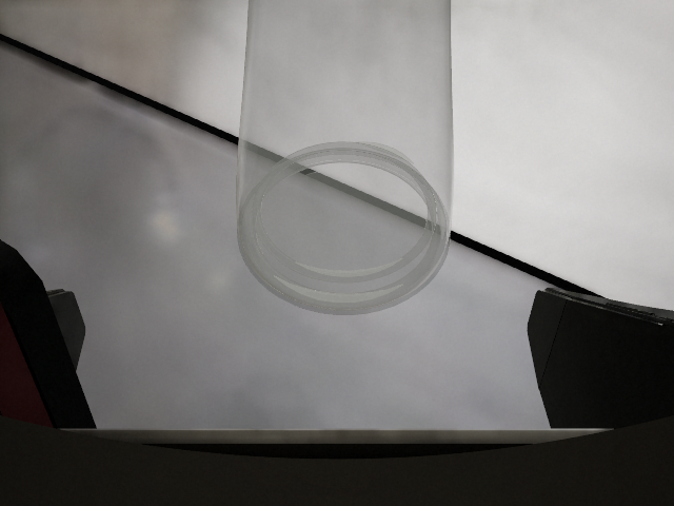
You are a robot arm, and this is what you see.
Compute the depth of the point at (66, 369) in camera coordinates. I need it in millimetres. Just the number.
41
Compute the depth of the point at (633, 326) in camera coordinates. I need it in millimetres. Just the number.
107
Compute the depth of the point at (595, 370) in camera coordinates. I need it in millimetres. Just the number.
121
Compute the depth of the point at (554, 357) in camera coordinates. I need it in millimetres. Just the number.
140
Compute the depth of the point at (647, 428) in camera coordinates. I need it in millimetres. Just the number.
17
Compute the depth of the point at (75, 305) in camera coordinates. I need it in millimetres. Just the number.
153
